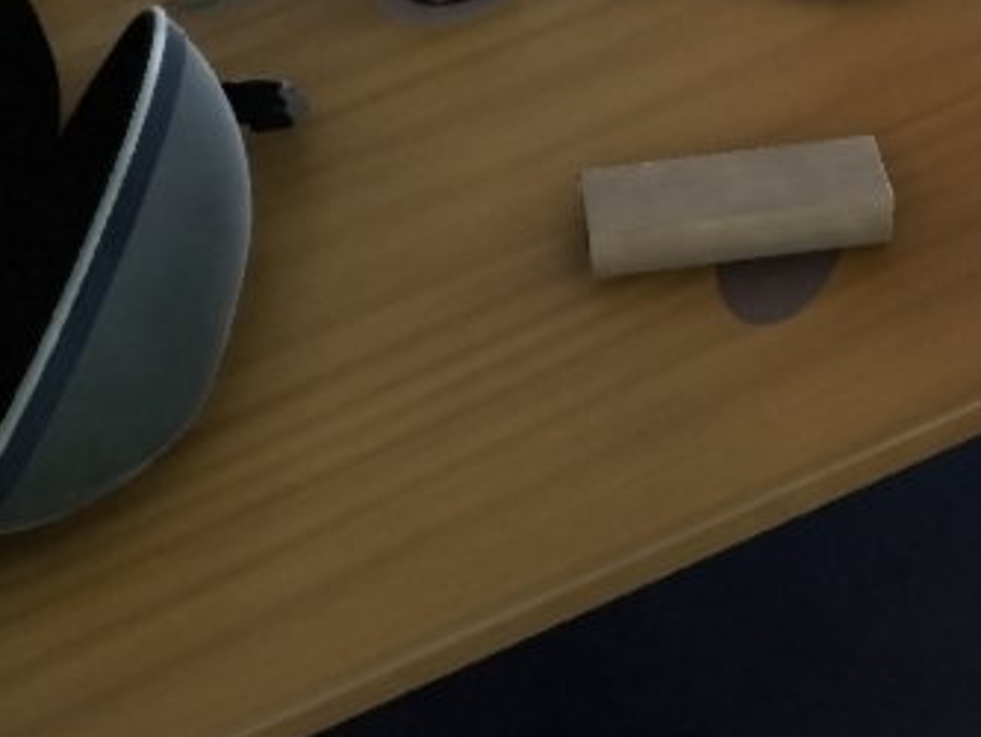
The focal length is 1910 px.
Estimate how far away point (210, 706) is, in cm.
38.8
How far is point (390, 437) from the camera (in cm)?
43.9
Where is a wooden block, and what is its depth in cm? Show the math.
Pixel: (764, 204)
Edges: (583, 225), (889, 186)
Apparent size = sqrt((889 - 583)**2 + (225 - 186)**2) = 308 px
True size ~ 7.5 cm
Distance from the camera = focal length * true size / apparent size = 1910 * 7.5 / 308 = 46.5 cm
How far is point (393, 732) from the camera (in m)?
1.019
